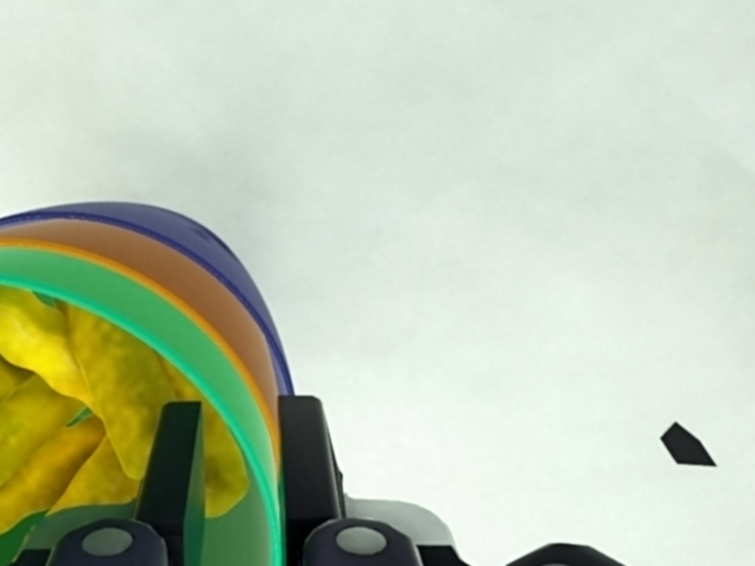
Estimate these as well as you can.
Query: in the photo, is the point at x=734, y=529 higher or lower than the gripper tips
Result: lower
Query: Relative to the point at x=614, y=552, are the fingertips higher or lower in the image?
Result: higher
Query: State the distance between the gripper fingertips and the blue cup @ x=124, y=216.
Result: 4.4 cm
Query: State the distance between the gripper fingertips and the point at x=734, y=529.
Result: 18.3 cm
